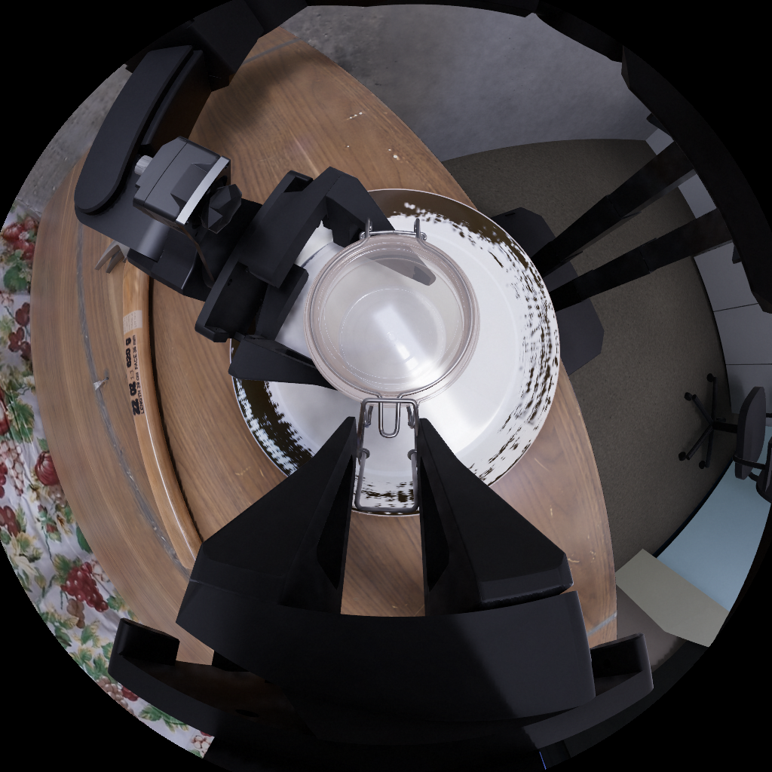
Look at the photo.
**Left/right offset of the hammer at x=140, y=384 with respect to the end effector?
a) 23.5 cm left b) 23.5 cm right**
a) 23.5 cm left

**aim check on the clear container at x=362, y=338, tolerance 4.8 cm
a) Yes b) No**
a) Yes

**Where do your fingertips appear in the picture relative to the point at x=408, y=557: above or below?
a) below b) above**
b) above

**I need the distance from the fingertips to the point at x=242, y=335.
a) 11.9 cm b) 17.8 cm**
a) 11.9 cm

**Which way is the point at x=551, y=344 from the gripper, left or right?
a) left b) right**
b) right

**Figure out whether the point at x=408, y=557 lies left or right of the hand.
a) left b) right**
b) right

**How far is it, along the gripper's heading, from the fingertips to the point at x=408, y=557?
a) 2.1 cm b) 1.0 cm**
b) 1.0 cm

